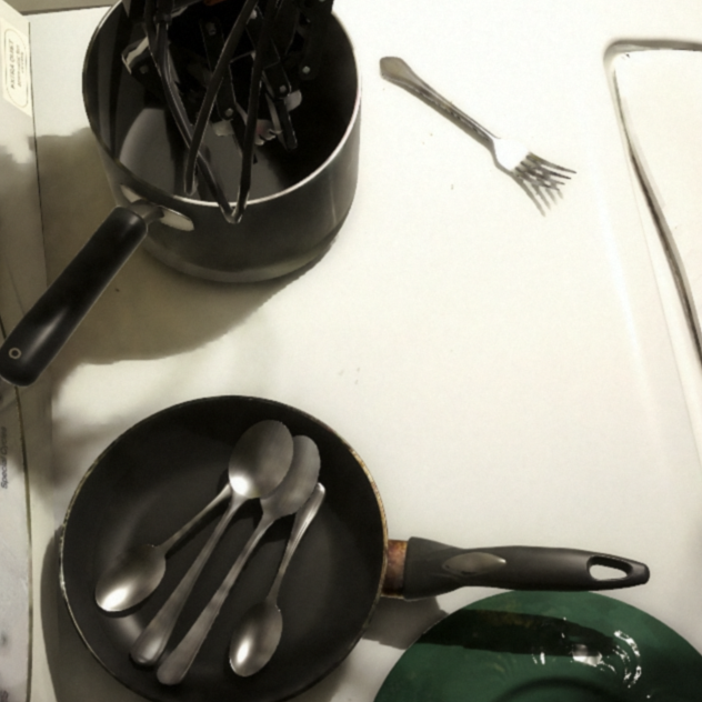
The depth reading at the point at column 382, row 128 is 1043 mm.
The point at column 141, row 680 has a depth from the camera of 855 mm.
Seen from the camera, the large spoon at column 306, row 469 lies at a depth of 911 mm.
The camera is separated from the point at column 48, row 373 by 962 mm.
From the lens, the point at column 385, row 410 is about 951 mm away.
